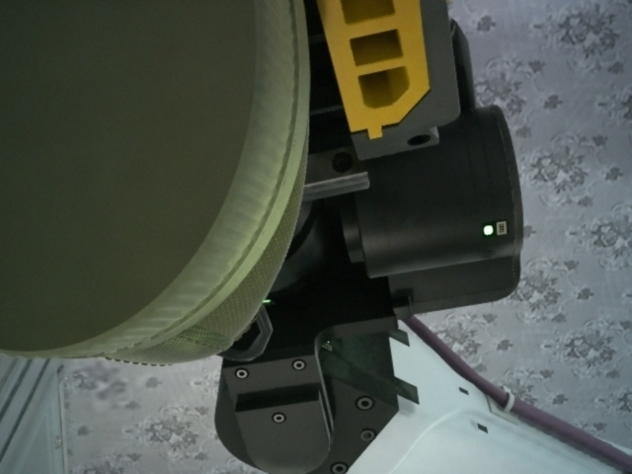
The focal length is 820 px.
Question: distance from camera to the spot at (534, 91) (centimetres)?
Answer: 65.7 cm

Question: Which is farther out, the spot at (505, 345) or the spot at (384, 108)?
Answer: the spot at (505, 345)

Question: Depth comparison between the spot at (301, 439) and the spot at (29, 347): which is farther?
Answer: the spot at (301, 439)

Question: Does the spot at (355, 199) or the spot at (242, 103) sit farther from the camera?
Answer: the spot at (355, 199)

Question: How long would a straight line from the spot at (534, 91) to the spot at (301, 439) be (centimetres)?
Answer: 43.6 cm

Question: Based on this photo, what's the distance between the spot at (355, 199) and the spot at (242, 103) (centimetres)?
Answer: 16.4 cm

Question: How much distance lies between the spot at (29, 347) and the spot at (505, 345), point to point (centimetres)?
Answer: 67.6 cm

